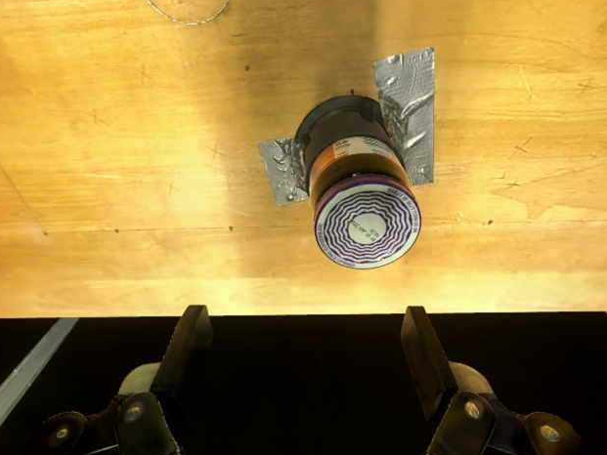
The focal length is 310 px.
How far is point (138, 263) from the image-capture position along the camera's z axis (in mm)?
388

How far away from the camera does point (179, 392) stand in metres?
0.106

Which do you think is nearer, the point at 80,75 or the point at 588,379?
the point at 80,75

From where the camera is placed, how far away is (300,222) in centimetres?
34.7

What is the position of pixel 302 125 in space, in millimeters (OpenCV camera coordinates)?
(-1, -94, 282)

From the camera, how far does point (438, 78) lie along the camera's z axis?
261 millimetres

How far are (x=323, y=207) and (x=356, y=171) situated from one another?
0.102ft

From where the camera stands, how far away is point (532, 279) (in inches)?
15.16

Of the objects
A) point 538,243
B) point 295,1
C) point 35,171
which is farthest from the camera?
point 538,243

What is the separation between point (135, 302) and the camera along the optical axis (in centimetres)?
42.8

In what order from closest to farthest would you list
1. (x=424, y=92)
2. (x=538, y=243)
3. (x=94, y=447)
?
1. (x=94, y=447)
2. (x=424, y=92)
3. (x=538, y=243)

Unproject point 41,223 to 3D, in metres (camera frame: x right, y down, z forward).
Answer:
(-0.302, -0.005, 0.358)

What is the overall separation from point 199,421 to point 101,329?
0.350 meters

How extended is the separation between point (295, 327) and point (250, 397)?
0.646 ft

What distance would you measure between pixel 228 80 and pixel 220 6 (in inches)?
2.08

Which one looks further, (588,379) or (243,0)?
(588,379)

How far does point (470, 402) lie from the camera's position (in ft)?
0.303

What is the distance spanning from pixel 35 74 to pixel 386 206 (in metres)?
0.321

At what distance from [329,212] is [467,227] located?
0.237 m

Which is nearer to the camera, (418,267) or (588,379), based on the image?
(418,267)

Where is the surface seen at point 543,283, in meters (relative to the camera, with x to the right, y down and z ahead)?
(0.307, 0.072, 0.388)

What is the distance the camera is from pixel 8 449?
0.522 metres

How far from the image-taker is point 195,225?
1.160 ft
